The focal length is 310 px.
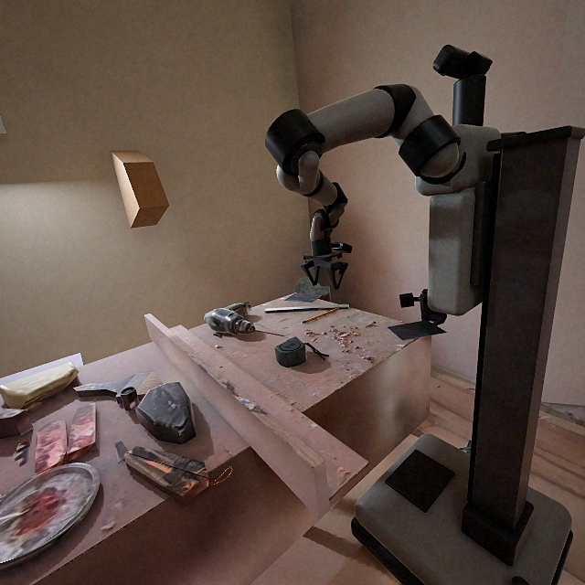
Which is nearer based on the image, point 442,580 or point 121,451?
point 121,451

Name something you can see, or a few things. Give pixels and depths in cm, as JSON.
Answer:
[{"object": "round shallow disc", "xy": [33, 515], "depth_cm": 43.1}, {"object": "dark grey scraper plate", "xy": [404, 334], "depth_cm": 83.9}, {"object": "dark grey faceted block", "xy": [162, 422], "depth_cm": 54.1}]

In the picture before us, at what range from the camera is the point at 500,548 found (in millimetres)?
792

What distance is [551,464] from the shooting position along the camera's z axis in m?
1.218

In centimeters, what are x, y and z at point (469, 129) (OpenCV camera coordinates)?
(34.7, -32.0, 59.9)

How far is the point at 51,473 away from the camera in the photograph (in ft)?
1.621

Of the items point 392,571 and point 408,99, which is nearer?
point 408,99

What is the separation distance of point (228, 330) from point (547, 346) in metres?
0.808

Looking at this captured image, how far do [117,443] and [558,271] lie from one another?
92.3 cm

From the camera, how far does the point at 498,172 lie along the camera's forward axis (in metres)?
0.609

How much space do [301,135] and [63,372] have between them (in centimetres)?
77.6

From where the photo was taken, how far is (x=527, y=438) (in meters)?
0.715

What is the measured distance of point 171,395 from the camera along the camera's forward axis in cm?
61.6

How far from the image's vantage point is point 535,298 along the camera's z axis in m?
0.610

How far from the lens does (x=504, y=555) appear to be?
0.789 metres

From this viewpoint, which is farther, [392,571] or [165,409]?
[392,571]

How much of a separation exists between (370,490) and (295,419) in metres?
0.707

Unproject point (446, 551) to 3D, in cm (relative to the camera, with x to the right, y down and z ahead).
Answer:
(42.2, 70.9, 83.7)
